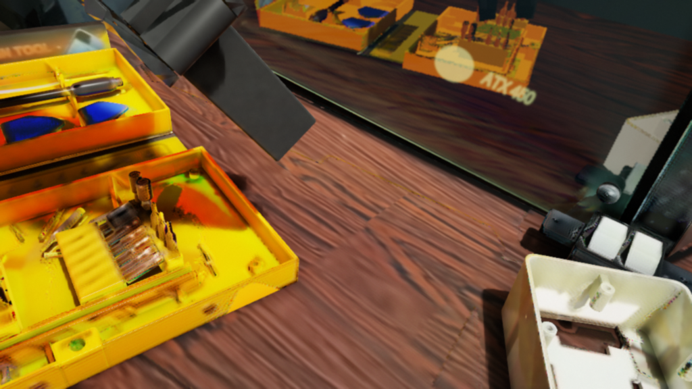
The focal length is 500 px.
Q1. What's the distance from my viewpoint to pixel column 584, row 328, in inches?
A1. 9.0 inches.

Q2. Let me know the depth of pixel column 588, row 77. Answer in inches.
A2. 9.7 inches.

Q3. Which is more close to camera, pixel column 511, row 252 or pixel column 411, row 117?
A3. Pixel column 511, row 252.

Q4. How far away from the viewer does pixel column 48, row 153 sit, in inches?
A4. 10.9 inches.

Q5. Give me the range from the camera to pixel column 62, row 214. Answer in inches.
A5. 9.9 inches.

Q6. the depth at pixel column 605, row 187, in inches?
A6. 10.1 inches.

